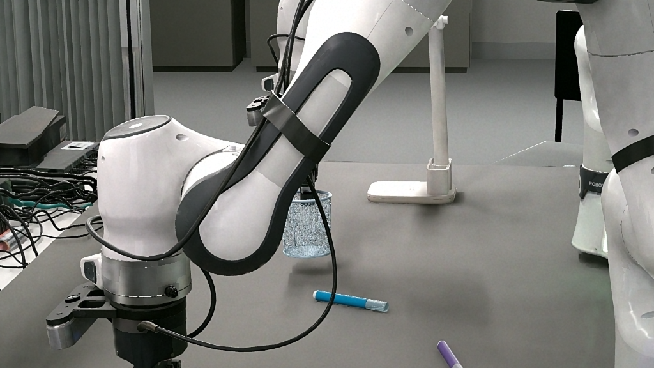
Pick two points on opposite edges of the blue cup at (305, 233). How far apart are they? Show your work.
True span ≈ 9.9 cm
Opposite edges: (304, 200), (307, 258)
Span in the image = √((307 - 304)² + (258 - 200)²) = 58 px
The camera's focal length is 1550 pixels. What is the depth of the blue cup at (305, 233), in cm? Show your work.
Depth = focal length · true span / span in the image = 1550 · 9.9 / 58 = 264.6 cm
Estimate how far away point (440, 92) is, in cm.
301.6
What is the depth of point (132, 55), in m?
3.378
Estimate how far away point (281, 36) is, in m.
2.531
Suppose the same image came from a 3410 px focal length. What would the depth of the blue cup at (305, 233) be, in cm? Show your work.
Depth = focal length · true span / span in the image = 3410 · 9.9 / 58 = 582.1 cm
